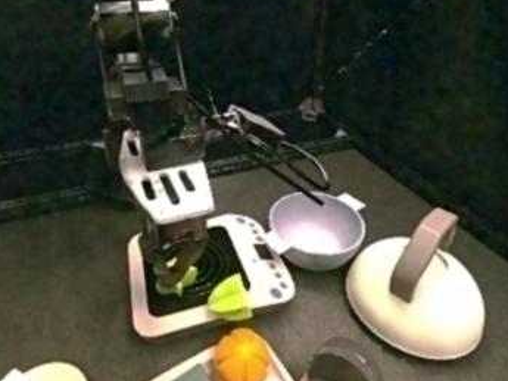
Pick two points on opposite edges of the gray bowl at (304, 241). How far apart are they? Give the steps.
True size ≈ 12.2 cm
Edge pixels: (269, 231), (365, 231)
Apparent size = 365 - 269 = 96 px
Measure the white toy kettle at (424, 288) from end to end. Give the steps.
True size ≈ 12.2 cm
Edge pixels: (355, 309), (471, 275)
Apparent size = √((471 - 355)² + (309 - 275)²) = 121 px
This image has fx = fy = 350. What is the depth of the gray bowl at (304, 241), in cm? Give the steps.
Depth = focal length · true size / apparent size = 350 · 12.2 / 96 = 44.5 cm
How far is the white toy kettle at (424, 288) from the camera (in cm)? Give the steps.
Depth = focal length · true size / apparent size = 350 · 12.2 / 121 = 35.3 cm
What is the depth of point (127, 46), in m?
0.24
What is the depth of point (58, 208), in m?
0.56
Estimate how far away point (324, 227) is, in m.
0.50
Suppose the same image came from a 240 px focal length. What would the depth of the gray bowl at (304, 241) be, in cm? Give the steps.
Depth = focal length · true size / apparent size = 240 · 12.2 / 96 = 30.5 cm
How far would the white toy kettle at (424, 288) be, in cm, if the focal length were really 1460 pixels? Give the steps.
Depth = focal length · true size / apparent size = 1460 · 12.2 / 121 = 147.2 cm
